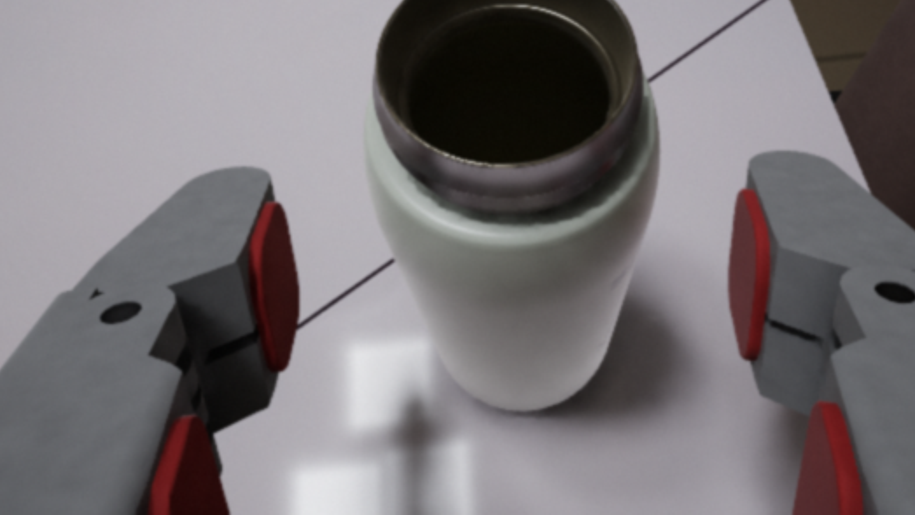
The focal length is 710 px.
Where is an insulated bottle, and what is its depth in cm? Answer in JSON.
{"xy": [523, 49], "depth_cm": 16.7}
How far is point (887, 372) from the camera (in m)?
0.095
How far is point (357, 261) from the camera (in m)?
0.283
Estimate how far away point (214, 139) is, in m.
0.313
